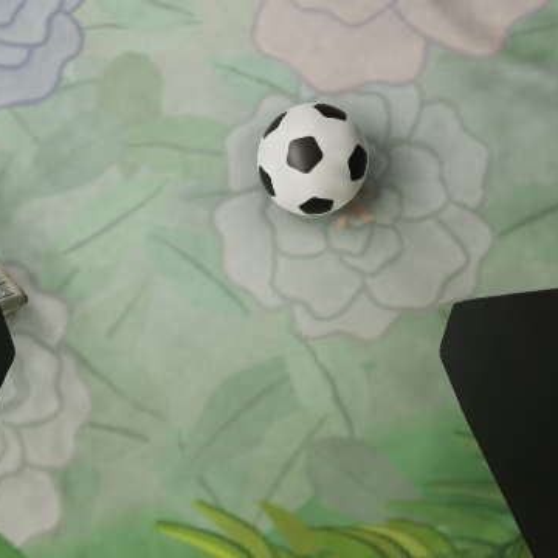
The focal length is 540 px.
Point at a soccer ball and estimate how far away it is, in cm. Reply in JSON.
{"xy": [324, 174], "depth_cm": 15.9}
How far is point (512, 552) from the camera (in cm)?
17.5
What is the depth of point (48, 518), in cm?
18.0
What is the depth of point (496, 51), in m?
0.194
